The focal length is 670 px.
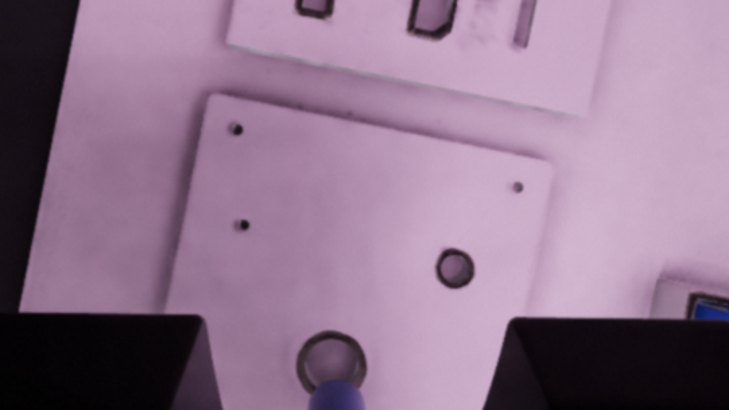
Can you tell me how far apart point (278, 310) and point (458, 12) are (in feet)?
0.359

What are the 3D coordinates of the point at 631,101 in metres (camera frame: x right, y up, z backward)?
(0.087, 0.034, -0.221)

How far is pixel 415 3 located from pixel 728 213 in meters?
0.124

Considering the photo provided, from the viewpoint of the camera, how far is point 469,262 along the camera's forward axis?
0.212 metres

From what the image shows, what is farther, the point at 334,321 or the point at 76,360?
the point at 334,321

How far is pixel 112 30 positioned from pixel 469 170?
0.124 m

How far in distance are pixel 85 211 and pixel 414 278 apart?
0.109 m

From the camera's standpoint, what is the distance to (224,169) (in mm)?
207

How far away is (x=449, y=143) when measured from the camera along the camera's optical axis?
0.210m

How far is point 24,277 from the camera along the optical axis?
22.0 centimetres

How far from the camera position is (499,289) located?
21.3 centimetres

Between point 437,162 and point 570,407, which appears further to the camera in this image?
point 437,162

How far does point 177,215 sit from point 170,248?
0.011 m

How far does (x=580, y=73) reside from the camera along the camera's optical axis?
211 millimetres

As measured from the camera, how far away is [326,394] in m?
0.174

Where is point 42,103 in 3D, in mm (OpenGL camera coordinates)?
(-108, 34, -217)

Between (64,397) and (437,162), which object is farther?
(437,162)

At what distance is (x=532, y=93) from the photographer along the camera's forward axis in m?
0.211

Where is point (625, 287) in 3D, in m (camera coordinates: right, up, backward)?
(0.086, -0.027, -0.225)

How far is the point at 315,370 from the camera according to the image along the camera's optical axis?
0.724ft

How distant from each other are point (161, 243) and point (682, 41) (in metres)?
0.183
